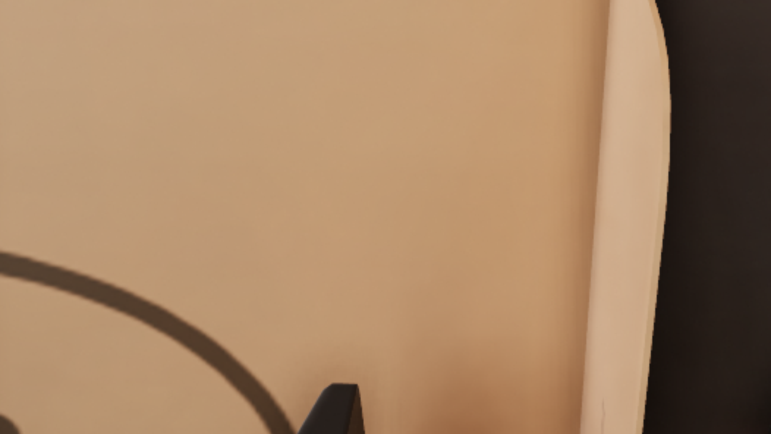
Along the gripper's pointing direction, would point (674, 166) lie beyond a 0.029 m advance? no
Checking alignment with point (674, 166): does the arm go left or right? right
How far is point (499, 204) from my fingertips? Roughly is fine. roughly 0.02 m
